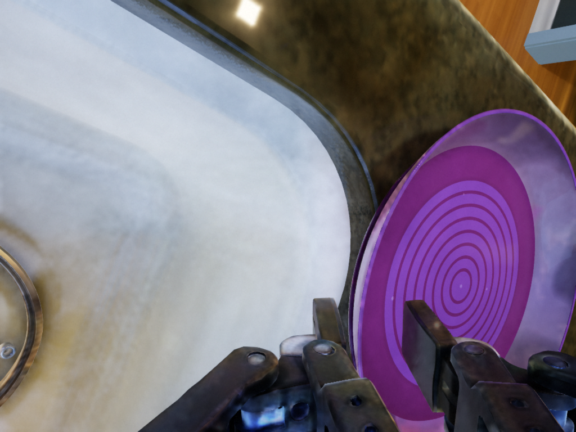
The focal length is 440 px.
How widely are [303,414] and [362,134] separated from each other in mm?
119

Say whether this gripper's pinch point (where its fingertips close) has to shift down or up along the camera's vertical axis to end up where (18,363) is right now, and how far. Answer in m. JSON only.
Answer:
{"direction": "down", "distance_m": 0.063}

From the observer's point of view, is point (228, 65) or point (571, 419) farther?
point (228, 65)

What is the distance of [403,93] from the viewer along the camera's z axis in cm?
20.3

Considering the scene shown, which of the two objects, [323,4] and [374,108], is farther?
[374,108]

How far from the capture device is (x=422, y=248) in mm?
220

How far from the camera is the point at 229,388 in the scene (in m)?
0.10

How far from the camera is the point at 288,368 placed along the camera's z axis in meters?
0.12

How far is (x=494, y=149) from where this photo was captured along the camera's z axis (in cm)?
24.2

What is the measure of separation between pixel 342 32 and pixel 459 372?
0.13 m

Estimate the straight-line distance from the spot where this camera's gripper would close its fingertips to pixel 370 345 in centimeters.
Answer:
4.9

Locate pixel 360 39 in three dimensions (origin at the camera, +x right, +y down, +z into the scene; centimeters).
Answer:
(3.0, -7.4, 18.5)

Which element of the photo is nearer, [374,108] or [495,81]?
[374,108]

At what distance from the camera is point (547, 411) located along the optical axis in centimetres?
8.9

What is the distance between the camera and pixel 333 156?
20.7 centimetres

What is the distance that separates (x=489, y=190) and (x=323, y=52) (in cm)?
13.0

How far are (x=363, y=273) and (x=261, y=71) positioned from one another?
0.287 ft

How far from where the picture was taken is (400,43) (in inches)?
7.77

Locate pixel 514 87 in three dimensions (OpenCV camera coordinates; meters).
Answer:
(0.127, -0.072, 0.250)

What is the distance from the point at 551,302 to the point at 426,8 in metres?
0.20

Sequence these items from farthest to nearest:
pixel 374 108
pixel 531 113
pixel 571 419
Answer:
1. pixel 531 113
2. pixel 374 108
3. pixel 571 419

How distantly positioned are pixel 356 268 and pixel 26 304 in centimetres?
24.2

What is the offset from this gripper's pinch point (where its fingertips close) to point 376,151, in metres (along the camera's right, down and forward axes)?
(0.010, -0.069, 0.032)

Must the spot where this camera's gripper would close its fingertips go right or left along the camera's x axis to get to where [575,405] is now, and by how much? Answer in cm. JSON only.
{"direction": "right", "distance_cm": 4.3}

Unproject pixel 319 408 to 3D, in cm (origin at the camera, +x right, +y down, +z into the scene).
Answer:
(0.7, 4.3, 9.9)

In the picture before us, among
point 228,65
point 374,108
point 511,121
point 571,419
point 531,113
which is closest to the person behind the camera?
point 571,419

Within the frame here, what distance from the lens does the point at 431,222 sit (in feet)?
0.73
